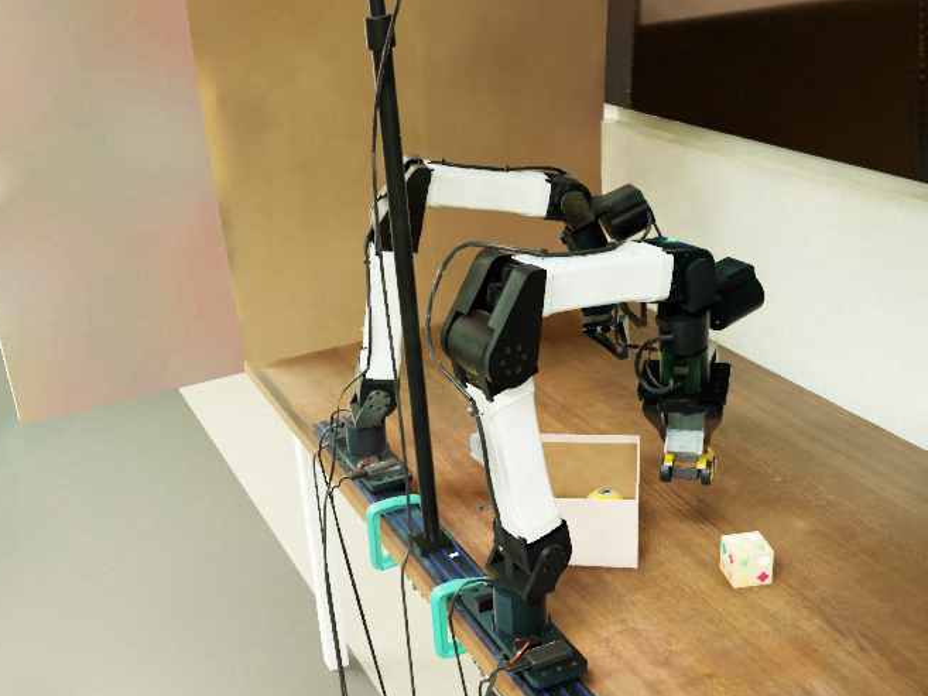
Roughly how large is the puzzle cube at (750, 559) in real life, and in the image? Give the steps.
Actual size: about 7.0 cm
Opposite edges: (720, 563), (774, 556)
Apparent size = sqrt((774 - 720)^2 + (563 - 556)^2) = 54 px
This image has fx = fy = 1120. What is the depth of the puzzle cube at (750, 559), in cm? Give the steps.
Depth = focal length * actual size / apparent size = 1120 * 7.0 / 54 = 145.2 cm
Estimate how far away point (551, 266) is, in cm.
112.9
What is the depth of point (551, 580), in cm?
126.5
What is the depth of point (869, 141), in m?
1.712
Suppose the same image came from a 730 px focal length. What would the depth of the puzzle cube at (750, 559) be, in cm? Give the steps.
Depth = focal length * actual size / apparent size = 730 * 7.0 / 54 = 94.6 cm
